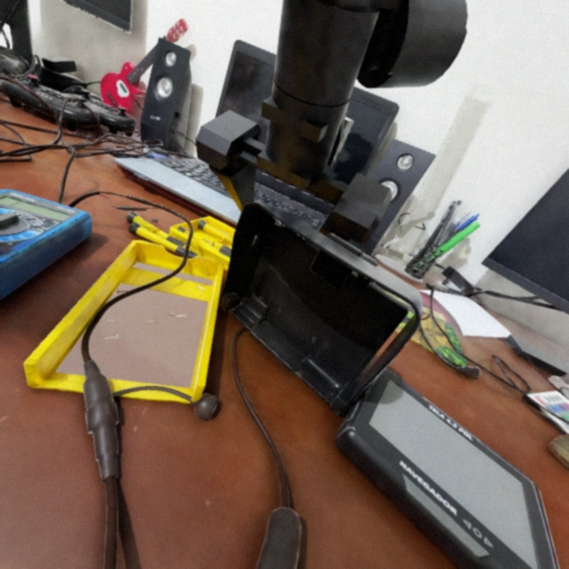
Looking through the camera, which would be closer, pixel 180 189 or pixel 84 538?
pixel 84 538

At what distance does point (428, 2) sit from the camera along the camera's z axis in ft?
0.523

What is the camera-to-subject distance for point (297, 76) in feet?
0.530

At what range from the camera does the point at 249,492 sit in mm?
126

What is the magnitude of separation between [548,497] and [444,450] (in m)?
0.110

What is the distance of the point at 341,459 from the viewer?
0.517 ft

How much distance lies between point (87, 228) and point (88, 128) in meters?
0.449

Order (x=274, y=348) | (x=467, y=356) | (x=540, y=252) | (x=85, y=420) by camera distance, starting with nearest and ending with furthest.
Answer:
(x=85, y=420) < (x=274, y=348) < (x=467, y=356) < (x=540, y=252)

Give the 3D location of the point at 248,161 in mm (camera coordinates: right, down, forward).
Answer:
(-34, -115, 240)

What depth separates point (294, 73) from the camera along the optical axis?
0.529ft

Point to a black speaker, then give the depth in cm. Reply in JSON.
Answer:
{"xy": [172, 64], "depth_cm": 53.1}

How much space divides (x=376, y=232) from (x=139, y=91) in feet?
2.050

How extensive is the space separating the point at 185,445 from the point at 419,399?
6.59 inches

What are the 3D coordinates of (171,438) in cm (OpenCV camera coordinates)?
(-5.9, 8.0, 13.3)

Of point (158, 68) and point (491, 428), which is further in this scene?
point (158, 68)

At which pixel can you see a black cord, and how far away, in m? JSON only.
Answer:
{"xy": [105, 445], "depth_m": 0.116}

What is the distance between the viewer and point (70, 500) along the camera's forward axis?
0.102 meters

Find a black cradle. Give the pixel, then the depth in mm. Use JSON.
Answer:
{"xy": [329, 351], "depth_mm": 201}

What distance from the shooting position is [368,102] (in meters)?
0.460

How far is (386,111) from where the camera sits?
0.457m

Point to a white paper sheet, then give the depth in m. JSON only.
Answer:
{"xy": [470, 313], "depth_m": 0.446}
